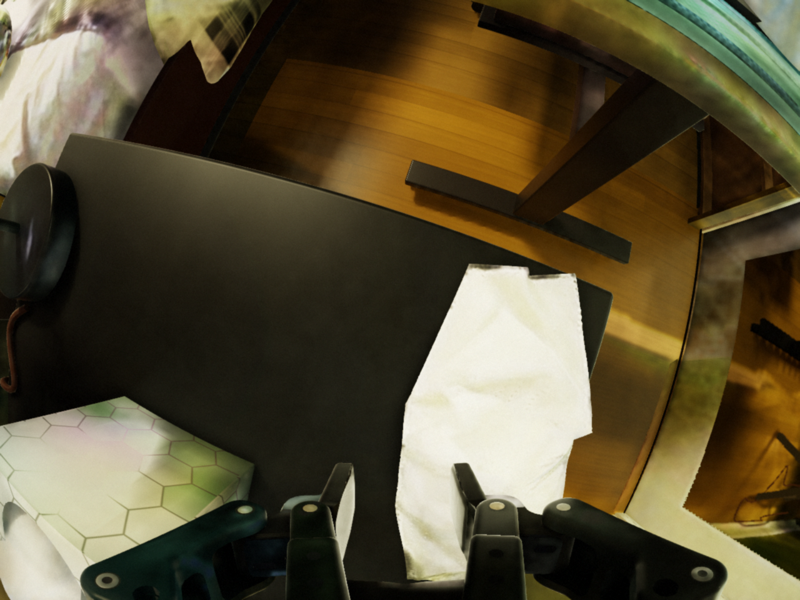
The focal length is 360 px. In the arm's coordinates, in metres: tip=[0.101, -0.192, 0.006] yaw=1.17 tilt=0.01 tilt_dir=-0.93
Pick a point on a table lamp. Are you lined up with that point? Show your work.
Table lamp: at (44, 232)
Going straight down, the gripper lands at: (402, 446)
Error right in the picture ≈ -0.269 m
Error up in the picture ≈ 0.127 m
Picture right, in the arm's axes = (cos(yaw), sin(yaw)) = (cos(1.17), sin(1.17)) = (0.390, 0.921)
Picture up, in the arm's axes = (-sin(yaw), cos(yaw)) = (-0.921, 0.390)
Move = error right × picture right + error up × picture up = -0.269 × (0.390, 0.921) + 0.127 × (-0.921, 0.390) = (-0.222, -0.198) m
Goal = tip + move = (0.101, -0.192) + (-0.222, -0.198) = (-0.121, -0.390) m
Length of the move = √((-0.222)² + (-0.198)²) = 0.297 m
Lined up (within 0.02 m)? 0.297 ≥ 0.02, so no
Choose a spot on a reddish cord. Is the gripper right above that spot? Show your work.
Reddish cord: at (24, 309)
Going straight down, the gripper lands at: (402, 446)
Error right in the picture ≈ -0.329 m
Error up in the picture ≈ 0.069 m
Picture right, in the arm's axes = (cos(yaw), sin(yaw)) = (cos(1.17), sin(1.17)) = (0.390, 0.921)
Picture up, in the arm's axes = (-sin(yaw), cos(yaw)) = (-0.921, 0.390)
Move = error right × picture right + error up × picture up = -0.329 × (0.390, 0.921) + 0.069 × (-0.921, 0.390) = (-0.192, -0.276) m
Goal = tip + move = (0.101, -0.192) + (-0.192, -0.276) = (-0.091, -0.468) m
Length of the move = √((-0.192)² + (-0.276)²) = 0.336 m
Lined up (within 0.02 m)? 0.336 ≥ 0.02, so no
